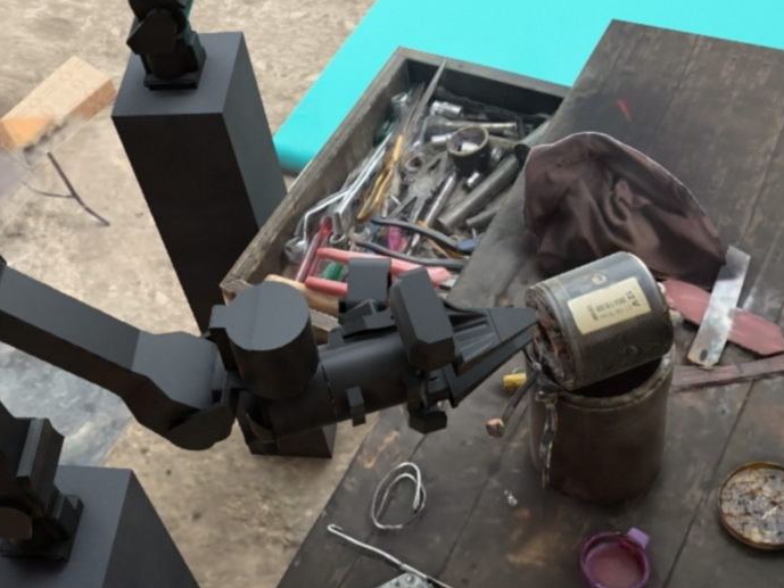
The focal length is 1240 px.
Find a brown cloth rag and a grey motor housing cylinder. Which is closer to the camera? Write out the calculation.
Brown cloth rag: at (593, 174), depth: about 115.8 cm
Grey motor housing cylinder: at (589, 299), depth: about 89.2 cm
Depths: 89.2 < 115.8
Answer: grey motor housing cylinder
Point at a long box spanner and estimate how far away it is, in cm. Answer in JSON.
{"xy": [468, 205], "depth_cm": 138.2}
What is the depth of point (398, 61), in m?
1.49
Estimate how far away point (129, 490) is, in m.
1.17
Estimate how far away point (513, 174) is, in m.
1.42
